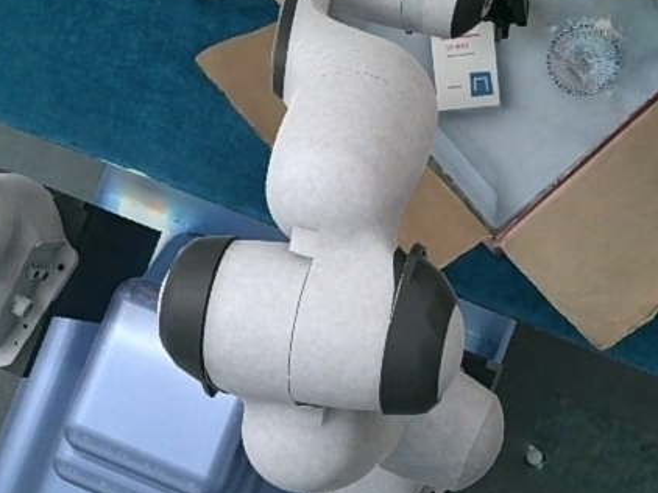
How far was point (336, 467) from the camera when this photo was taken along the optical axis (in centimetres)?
119.7

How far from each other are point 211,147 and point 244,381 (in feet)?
2.520

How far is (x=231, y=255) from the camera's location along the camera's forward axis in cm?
115.2

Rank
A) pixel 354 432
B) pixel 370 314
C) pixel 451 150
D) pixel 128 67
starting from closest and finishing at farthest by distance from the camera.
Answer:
pixel 370 314
pixel 354 432
pixel 451 150
pixel 128 67

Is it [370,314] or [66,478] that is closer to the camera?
[370,314]

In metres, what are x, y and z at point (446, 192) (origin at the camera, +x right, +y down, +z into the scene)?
(0.119, -0.054, 1.656)

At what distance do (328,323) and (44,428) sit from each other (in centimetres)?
120.4

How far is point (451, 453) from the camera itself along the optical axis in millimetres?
1423

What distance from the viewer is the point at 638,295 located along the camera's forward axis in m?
1.591

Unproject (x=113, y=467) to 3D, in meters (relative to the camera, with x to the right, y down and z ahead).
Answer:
(-0.251, 0.256, 1.917)

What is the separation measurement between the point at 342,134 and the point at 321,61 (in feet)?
0.344

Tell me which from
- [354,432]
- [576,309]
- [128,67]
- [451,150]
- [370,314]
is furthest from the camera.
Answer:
[128,67]

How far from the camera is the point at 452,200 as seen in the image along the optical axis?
65.05 inches

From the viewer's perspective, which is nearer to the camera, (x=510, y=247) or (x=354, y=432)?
(x=354, y=432)

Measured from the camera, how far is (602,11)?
1.795 meters

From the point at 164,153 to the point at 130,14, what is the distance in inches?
6.71

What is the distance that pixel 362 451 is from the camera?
1.213 meters

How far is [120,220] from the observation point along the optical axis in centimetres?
206.1

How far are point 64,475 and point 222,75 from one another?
1.925ft

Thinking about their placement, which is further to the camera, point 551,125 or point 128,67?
point 128,67

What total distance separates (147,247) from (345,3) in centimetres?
87.4

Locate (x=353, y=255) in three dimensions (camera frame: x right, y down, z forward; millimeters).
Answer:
(17, 6, 1137)

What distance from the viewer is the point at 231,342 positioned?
1134 millimetres
